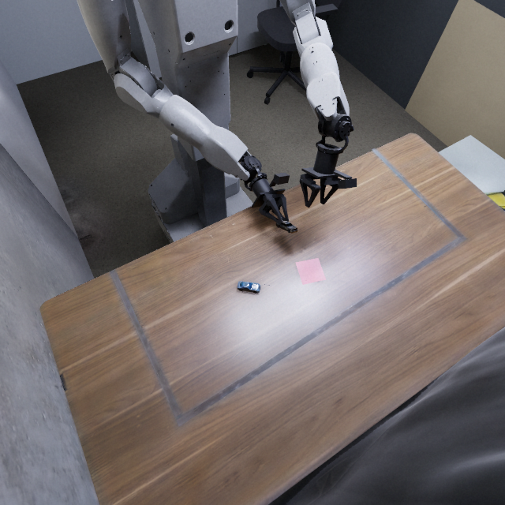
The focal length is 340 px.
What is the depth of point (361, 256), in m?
1.087
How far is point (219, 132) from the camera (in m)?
1.056
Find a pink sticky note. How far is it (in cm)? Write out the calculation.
Pixel: (311, 271)
Opposite edges: (308, 259), (313, 282)
Apparent span = √((313 − 308)² + (282 − 259)²) = 24 px
True span ≈ 7.6 cm
Depth = focal length × true span / apparent span = 340 × 7.6 / 24 = 107.7 cm
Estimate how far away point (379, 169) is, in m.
1.271
